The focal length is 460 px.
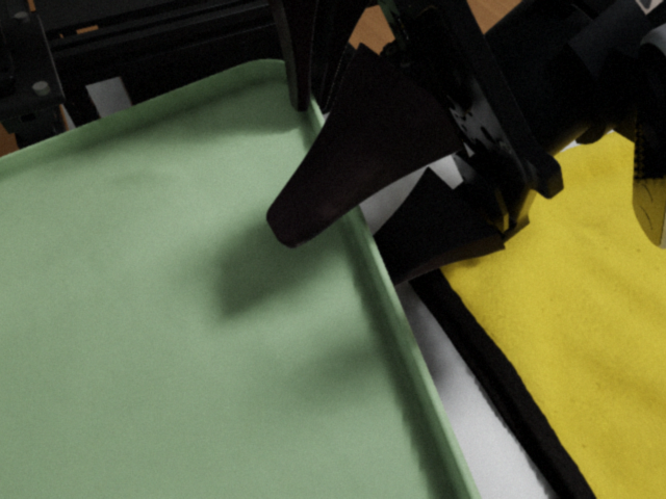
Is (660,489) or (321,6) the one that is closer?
(660,489)

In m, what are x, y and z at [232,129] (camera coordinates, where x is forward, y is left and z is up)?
(0.278, 0.061, 0.073)

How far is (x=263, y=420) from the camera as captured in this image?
185mm

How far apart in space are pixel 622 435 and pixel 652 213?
13.0 cm

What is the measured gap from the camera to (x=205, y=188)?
25.7cm

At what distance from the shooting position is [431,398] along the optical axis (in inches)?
6.45

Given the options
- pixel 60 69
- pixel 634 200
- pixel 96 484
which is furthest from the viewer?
pixel 60 69

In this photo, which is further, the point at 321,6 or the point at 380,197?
the point at 380,197

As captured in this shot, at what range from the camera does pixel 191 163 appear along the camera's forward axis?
270 mm

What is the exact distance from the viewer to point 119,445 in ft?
0.630

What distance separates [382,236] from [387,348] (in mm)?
65

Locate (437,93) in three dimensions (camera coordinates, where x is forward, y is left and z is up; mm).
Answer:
(158, -36, 54)

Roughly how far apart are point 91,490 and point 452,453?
0.472 feet

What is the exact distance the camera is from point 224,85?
293mm

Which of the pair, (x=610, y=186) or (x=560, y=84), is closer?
(x=560, y=84)

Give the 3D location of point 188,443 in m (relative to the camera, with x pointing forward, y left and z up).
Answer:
(0.186, 0.059, -0.079)

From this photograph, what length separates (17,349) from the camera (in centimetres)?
22.8

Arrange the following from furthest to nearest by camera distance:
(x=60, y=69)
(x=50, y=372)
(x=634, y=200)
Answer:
(x=60, y=69) > (x=50, y=372) > (x=634, y=200)

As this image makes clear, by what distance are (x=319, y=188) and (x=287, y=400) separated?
0.087m

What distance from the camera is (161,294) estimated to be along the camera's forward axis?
0.744 ft

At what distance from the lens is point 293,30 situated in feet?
0.745

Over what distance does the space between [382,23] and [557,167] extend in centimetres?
188.2

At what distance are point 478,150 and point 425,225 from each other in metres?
0.042
